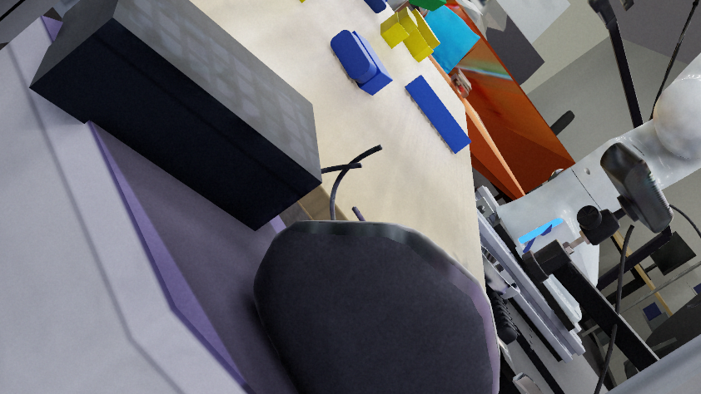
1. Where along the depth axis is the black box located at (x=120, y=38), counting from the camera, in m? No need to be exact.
0.29
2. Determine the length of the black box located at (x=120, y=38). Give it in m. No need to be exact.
0.14
